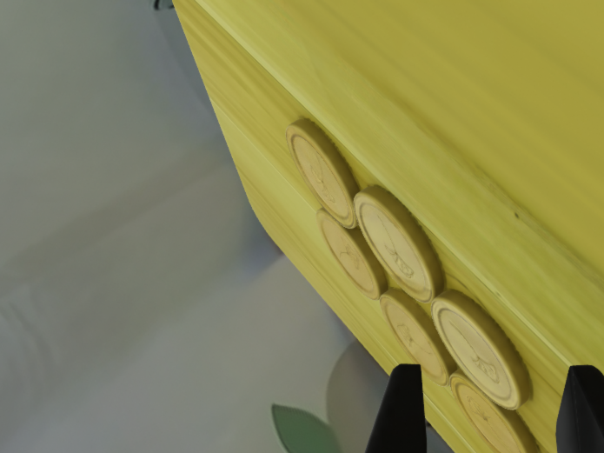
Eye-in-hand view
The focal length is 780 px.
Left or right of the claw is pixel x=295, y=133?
Left
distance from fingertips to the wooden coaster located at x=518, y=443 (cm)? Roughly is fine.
Around 40 cm
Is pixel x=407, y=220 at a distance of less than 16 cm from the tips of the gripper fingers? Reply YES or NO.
NO
